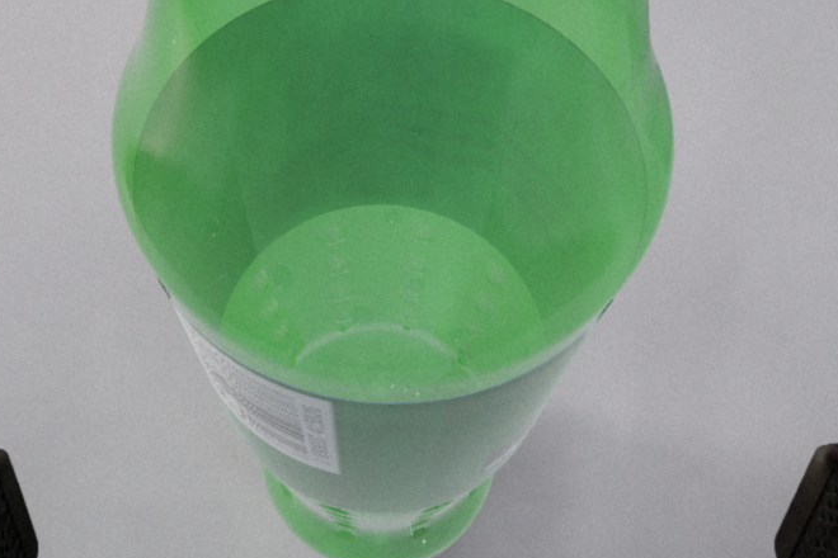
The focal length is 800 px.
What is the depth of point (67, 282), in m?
0.265
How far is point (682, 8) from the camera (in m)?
0.324
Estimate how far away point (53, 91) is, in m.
0.302
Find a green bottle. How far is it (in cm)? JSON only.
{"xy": [306, 89], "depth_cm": 5.7}
